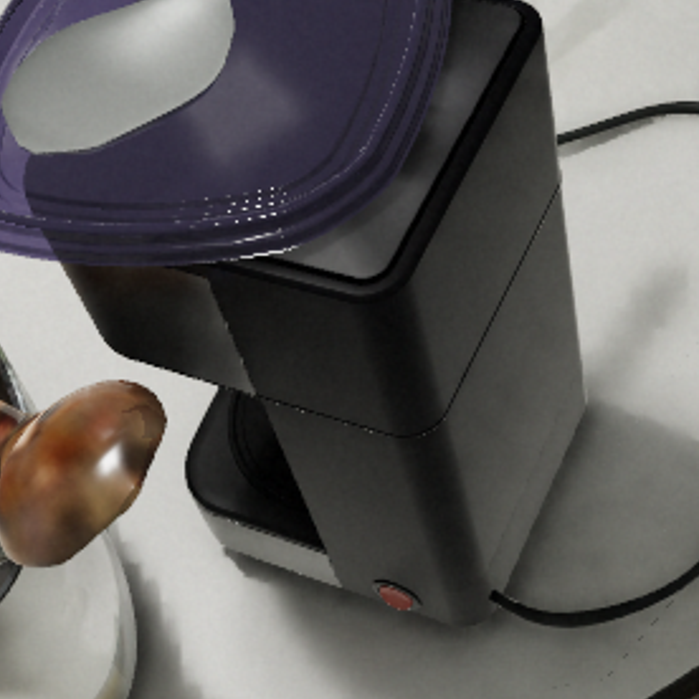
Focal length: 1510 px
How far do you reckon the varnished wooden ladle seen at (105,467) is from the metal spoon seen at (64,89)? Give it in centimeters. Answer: 14.0 cm.
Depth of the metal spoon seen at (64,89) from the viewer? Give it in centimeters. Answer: 52.1 cm.
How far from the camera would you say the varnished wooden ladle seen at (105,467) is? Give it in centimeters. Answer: 46.8 cm.
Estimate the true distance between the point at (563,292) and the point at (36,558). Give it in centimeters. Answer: 25.5 cm.
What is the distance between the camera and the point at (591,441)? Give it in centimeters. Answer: 70.9 cm.
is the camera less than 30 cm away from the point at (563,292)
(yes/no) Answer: No.
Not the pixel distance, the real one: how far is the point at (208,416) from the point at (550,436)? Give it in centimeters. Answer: 15.8 cm.
